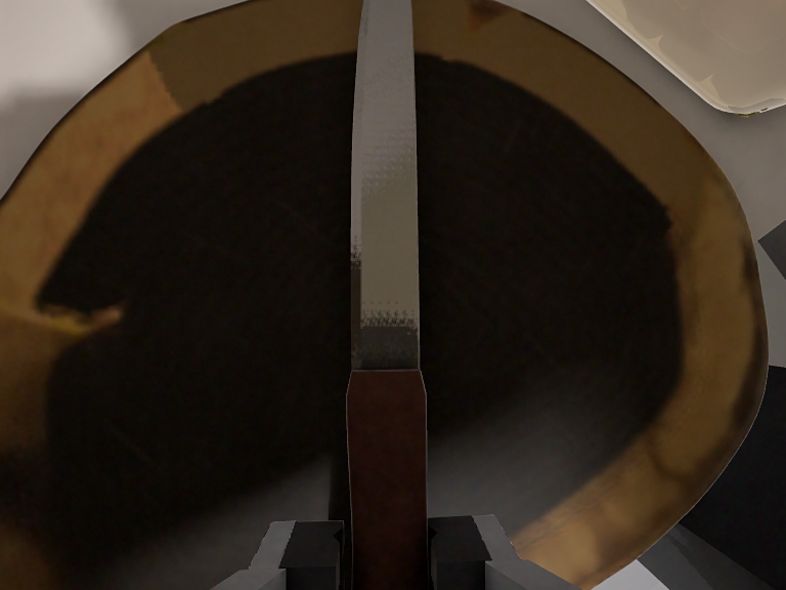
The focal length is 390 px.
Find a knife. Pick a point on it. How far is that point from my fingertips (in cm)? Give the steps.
Where the fingertips would meet: pixel (384, 548), depth ≈ 8.4 cm
Knife: pixel (380, 93), depth ≈ 8.1 cm
Forward = object depth − fingertip depth = 8.1 − 8.4 = -0.3 cm
Right of the fingertips ≈ -0.1 cm
Down from the fingertips ≈ -9.6 cm
Total distance = √(forward² + right² + down²) = √((-0.3)² + (-0.1)² + (-9.6)²) = 9.6 cm
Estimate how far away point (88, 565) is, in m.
0.109
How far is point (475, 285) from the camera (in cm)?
12.0
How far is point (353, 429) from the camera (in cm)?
7.5
